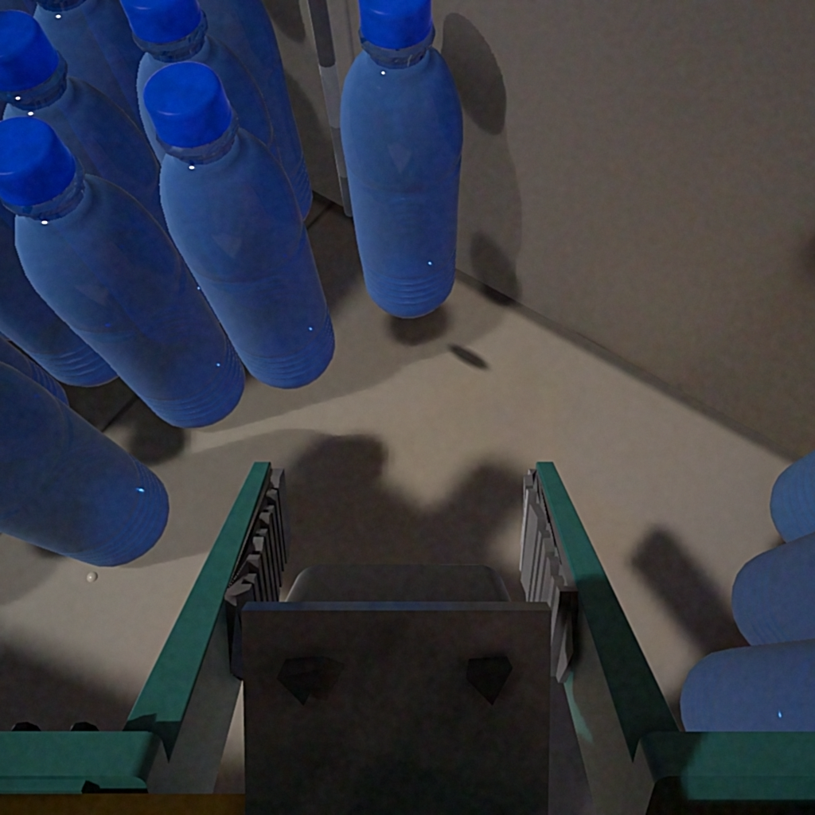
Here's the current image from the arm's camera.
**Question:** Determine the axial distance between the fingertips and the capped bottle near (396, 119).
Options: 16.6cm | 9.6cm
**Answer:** 16.6cm

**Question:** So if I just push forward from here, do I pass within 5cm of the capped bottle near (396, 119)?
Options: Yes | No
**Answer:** No

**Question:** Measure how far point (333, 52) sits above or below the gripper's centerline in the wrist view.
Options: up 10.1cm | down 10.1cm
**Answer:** up 10.1cm

